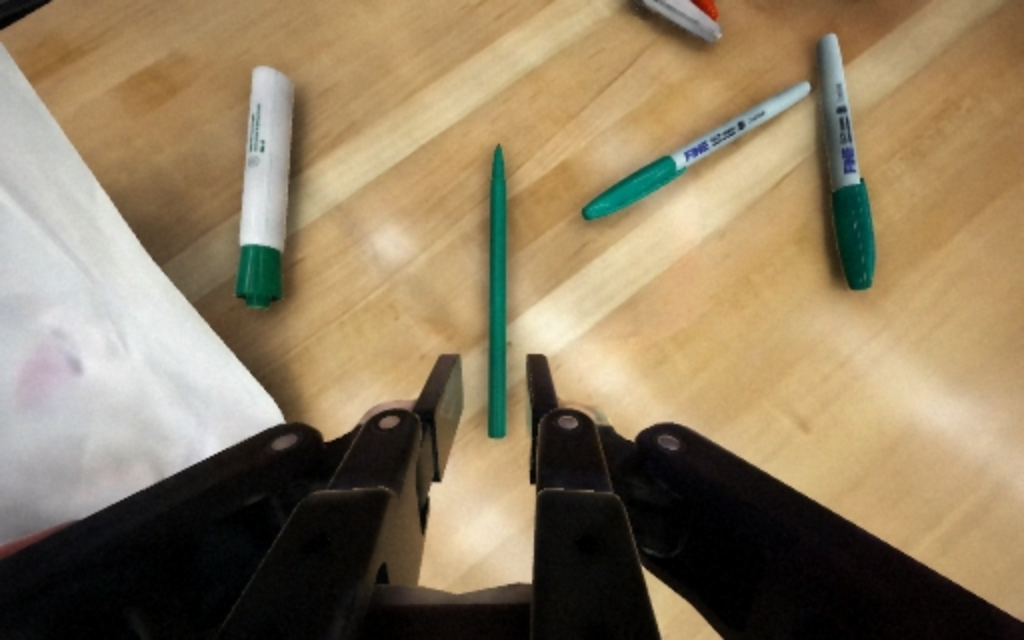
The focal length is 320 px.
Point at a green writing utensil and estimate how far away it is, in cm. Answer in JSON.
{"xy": [499, 379], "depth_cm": 14.8}
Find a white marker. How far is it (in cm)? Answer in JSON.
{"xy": [267, 101], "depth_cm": 15.6}
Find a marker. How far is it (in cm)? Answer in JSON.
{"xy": [839, 121], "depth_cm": 16.3}
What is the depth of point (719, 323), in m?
0.159
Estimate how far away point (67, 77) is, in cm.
17.6
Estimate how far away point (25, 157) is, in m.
0.118
